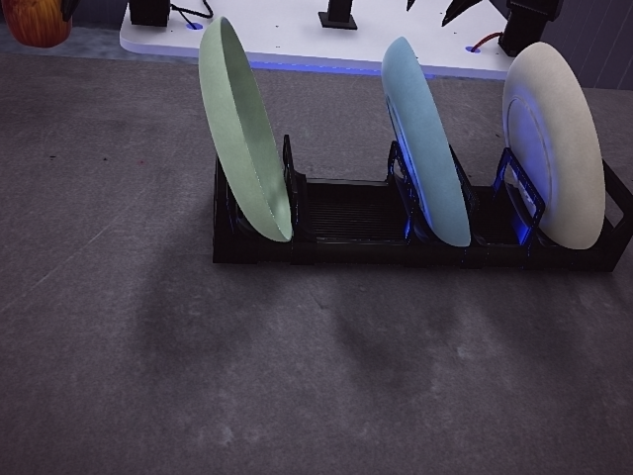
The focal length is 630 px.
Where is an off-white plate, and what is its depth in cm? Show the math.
Position in the image: (560, 157)
Edges: (522, 50), (588, 248)
Span in the image = √((588 - 522)² + (248 - 50)²) = 209 px
Actual span ≈ 18.7 cm
Distance = focal length · actual span / span in the image = 630 · 18.7 / 209 = 56.4 cm
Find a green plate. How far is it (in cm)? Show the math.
Position in the image: (243, 169)
Edges: (209, 24), (274, 240)
Span in the image = √((274 - 209)² + (240 - 24)²) = 226 px
Actual span ≈ 17.5 cm
Distance = focal length · actual span / span in the image = 630 · 17.5 / 226 = 48.8 cm
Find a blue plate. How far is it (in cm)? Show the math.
Position in the image: (405, 104)
Edges: (390, 45), (457, 246)
Span in the image = √((457 - 390)² + (246 - 45)²) = 212 px
Actual span ≈ 18.0 cm
Distance = focal length · actual span / span in the image = 630 · 18.0 / 212 = 53.5 cm
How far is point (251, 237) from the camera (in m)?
0.559
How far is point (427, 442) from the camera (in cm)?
45.4
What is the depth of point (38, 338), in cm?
47.8
